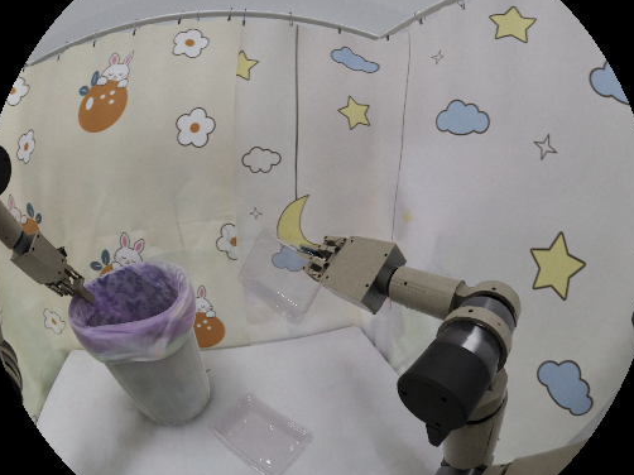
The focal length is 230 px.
pixel (327, 385) distance from viewpoint:
0.491 meters.
range offset pixel (258, 348) behind pixel (380, 449):
0.289 meters.
camera range to the trash can at (147, 336):
0.244 meters.
pixel (162, 348) camera distance:
0.262 meters.
pixel (490, 322) or pixel (419, 431) farther away:
Pixel (419, 431).
est. distance the trash can at (147, 336) to pixel (419, 431):
0.542 meters.
